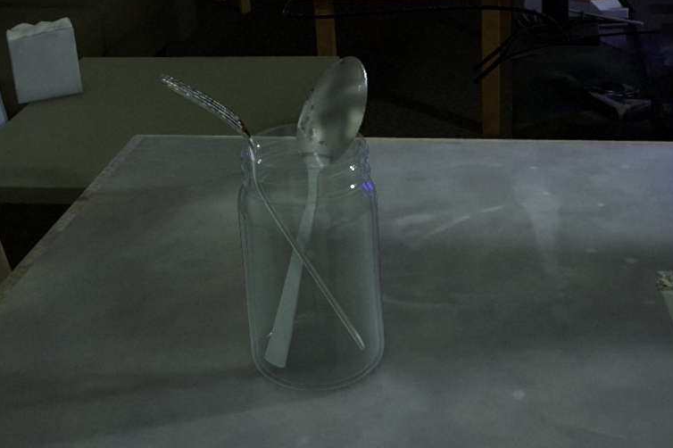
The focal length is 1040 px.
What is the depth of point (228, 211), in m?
0.79
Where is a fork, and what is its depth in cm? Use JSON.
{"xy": [233, 121], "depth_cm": 53.8}
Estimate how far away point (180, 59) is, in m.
2.14
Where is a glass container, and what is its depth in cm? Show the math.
Pixel: (292, 296)
Edges: (242, 259), (380, 253)
Size in the image = √((380 − 242)² + (259 − 253)²) = 138 px
Real size ≈ 7.5 cm
Depth = focal length × real size ÷ size in the image = 1040 × 7.5 ÷ 138 = 56.5 cm
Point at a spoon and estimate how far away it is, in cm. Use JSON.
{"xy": [338, 111], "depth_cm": 56.7}
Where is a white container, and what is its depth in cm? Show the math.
Pixel: (35, 64)
Edges: (38, 23), (51, 98)
Size in the image = √((51 − 38)² + (98 − 23)²) = 76 px
Real size ≈ 14.2 cm
Depth = focal length × real size ÷ size in the image = 1040 × 14.2 ÷ 76 = 194.3 cm
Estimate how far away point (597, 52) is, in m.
1.16
